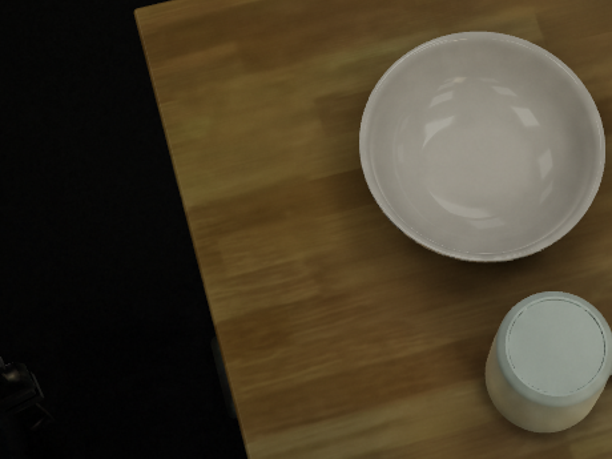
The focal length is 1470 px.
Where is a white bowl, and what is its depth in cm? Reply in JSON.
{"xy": [479, 192], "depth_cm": 97.3}
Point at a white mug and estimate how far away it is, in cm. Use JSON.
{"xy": [558, 375], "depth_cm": 85.3}
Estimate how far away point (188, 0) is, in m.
1.022
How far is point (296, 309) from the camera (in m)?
0.951
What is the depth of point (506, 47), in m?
0.966
